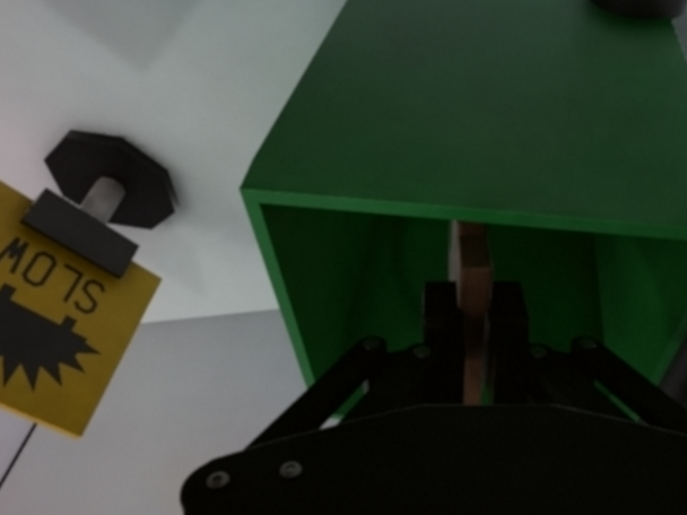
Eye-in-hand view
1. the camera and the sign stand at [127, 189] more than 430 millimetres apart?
nope
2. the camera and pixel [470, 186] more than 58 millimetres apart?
yep
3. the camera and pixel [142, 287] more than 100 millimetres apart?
yep
